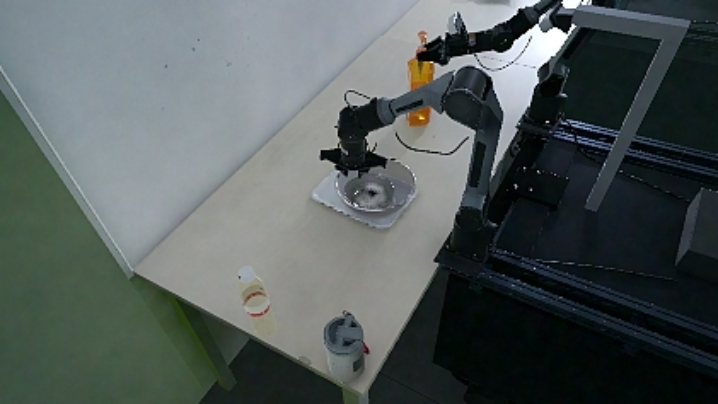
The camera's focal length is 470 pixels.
In the real world, how wide is the flask? Answer in millimeters.
75mm.
Depth estimate for the flask, please. Answer in millimeters.
907mm.
